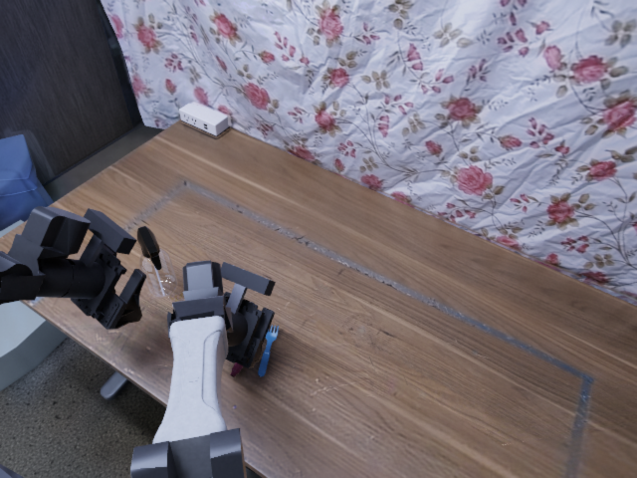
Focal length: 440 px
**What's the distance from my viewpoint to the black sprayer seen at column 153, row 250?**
approx. 78.9 cm

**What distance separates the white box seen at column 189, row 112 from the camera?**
approx. 132.3 cm

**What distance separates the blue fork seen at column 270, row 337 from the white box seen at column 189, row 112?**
approx. 78.1 cm

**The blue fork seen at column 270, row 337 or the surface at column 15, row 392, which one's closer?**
the blue fork seen at column 270, row 337

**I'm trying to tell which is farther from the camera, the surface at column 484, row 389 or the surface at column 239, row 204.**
the surface at column 239, row 204

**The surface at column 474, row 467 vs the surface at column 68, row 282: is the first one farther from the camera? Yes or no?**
yes

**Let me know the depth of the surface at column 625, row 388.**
approx. 86.0 cm

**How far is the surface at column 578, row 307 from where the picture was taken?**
approx. 98.3 cm

